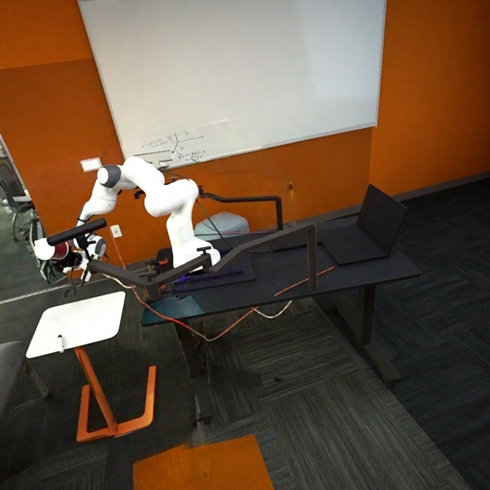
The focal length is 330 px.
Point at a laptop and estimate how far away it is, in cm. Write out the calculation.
Position in the image: (377, 225)
Endpoints: (334, 260), (399, 202)
Span in the image = sqrt((399 - 334)^2 + (260 - 202)^2) = 87 px
Physical span: about 38.7 cm
Depth = focal length * physical span / span in the image = 330 * 38.7 / 87 = 146.8 cm
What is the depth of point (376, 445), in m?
1.553
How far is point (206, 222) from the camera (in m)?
2.908
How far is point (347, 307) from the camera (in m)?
2.246
